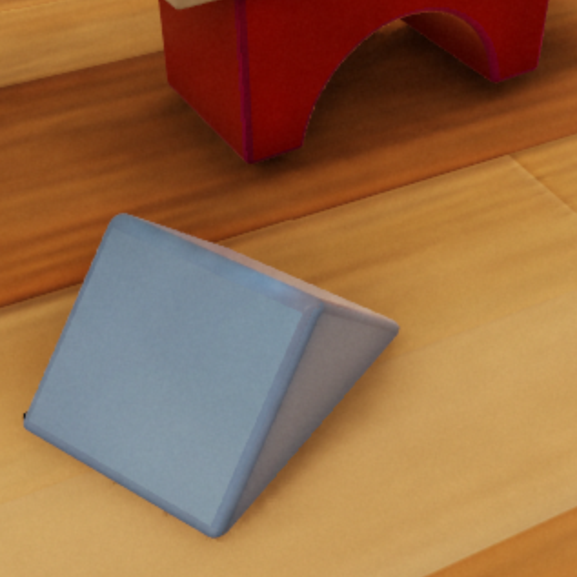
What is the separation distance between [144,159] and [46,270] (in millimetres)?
29

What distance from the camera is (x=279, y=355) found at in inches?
4.29

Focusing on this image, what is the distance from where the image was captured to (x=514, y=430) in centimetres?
12.1

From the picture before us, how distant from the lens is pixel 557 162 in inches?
6.38

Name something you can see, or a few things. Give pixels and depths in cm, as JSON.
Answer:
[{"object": "blue triangular block", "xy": [212, 412], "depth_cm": 11.1}]

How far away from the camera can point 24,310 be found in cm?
13.8

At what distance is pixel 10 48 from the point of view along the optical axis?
0.633 feet

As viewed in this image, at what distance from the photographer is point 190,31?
15.9 cm

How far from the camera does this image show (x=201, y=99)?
165 millimetres

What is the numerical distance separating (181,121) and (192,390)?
0.07 meters

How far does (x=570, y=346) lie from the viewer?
0.13 meters

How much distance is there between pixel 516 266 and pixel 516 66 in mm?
50

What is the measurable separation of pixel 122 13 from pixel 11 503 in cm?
11.9

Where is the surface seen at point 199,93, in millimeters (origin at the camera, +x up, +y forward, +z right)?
(32, 165, -14)

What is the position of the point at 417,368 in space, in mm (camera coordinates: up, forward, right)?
(-10, 128, 16)
